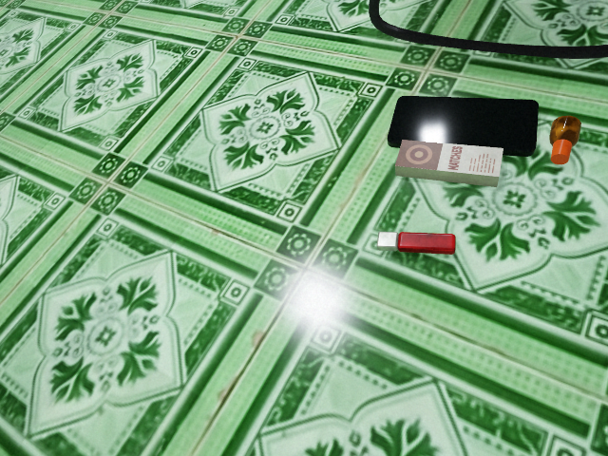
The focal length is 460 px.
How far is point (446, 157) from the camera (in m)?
0.66
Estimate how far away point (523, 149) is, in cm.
65.1
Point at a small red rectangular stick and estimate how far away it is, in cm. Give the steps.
Location: (388, 240)
Edges: (377, 240), (455, 244)
Span in pixels = sqrt((455 - 377)^2 + (244 - 240)^2) = 78 px
Real span: about 10.2 cm
Depth = focal length * real span / span in pixels = 460 * 10.2 / 78 = 60.2 cm
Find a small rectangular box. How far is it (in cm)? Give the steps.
Location: (446, 160)
Edges: (398, 156), (500, 167)
Span in pixels = sqrt((500 - 398)^2 + (167 - 156)^2) = 103 px
Real span: about 14.3 cm
Depth = focal length * real span / span in pixels = 460 * 14.3 / 103 = 63.9 cm
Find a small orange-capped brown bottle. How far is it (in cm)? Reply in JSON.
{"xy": [564, 126], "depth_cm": 62.8}
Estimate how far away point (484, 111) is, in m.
0.71
